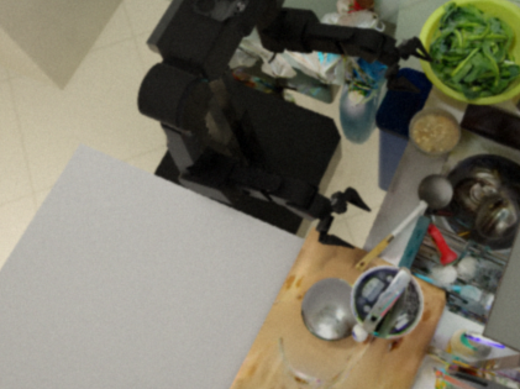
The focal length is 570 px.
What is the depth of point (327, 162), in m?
2.201
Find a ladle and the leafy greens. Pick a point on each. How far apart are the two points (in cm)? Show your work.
Ladle: pixel (437, 188), depth ≈ 162.2 cm
Leafy greens: pixel (476, 17), depth ≈ 167.6 cm
Difference across the image ≈ 51.0 cm
Depth difference = 167.6 - 162.2 = 5.4 cm
Distance = √(difference across the image² + depth difference²) = √(51.0² + 5.4²) = 51.3 cm
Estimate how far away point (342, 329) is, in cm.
148.2
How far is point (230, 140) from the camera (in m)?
1.865
